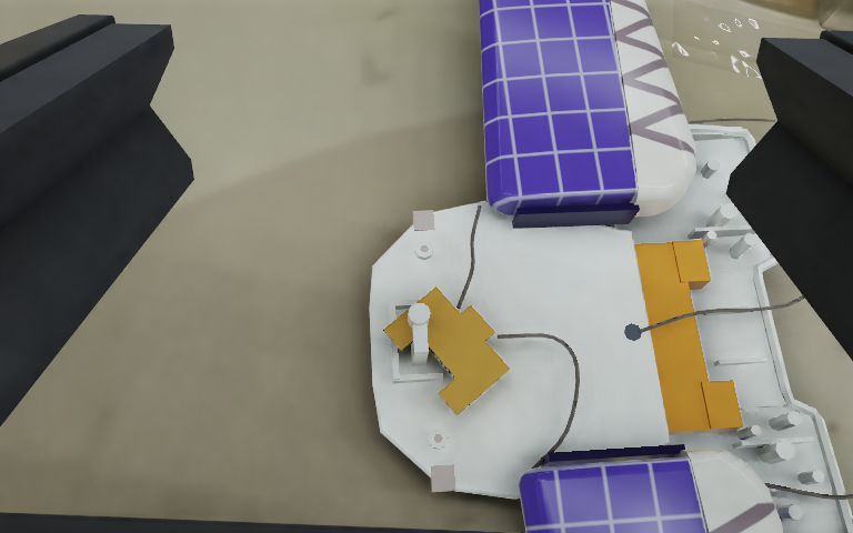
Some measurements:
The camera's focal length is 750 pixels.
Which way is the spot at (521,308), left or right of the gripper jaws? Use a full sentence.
To line up with the spot at (521,308), the gripper must shift right.
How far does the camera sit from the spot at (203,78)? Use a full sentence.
The spot at (203,78) lies at roughly 20.7 centimeters from the camera.
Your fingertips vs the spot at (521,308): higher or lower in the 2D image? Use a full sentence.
In the 2D image, the fingertips appear higher than the spot at (521,308).
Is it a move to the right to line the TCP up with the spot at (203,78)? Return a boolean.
false
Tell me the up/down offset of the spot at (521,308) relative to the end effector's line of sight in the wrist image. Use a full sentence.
In the tool frame, the up-or-down offset from the tool line to the spot at (521,308) is 6.3 centimeters down.
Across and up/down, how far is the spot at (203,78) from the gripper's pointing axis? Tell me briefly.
Shift 7.0 centimeters left and 2.6 centimeters down.
